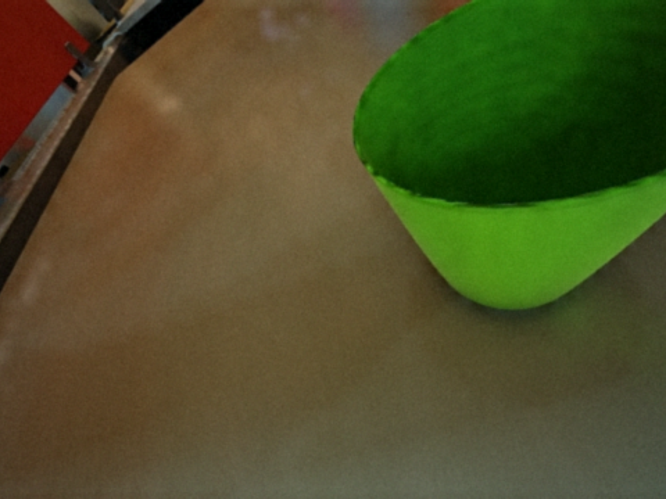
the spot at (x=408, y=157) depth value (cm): 11.4
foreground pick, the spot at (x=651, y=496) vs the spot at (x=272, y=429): spot at (x=651, y=496)
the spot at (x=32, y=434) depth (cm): 20.4
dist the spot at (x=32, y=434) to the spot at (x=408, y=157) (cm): 32.9
